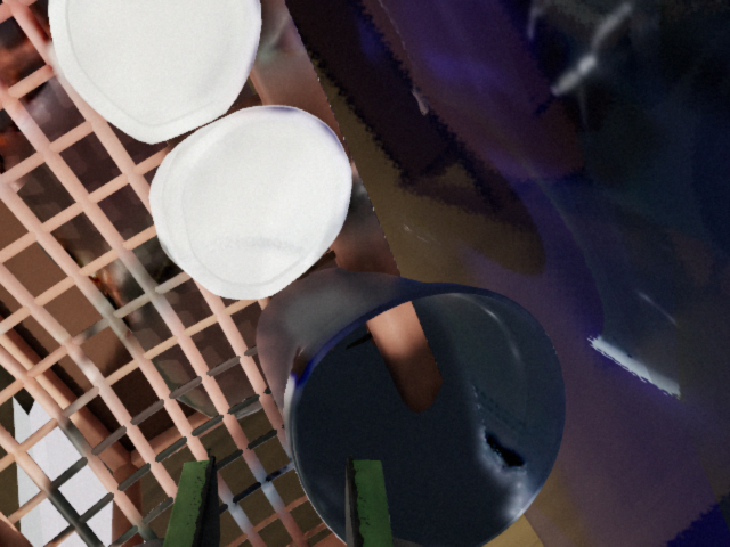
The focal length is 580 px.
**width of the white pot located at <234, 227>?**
0.064 metres

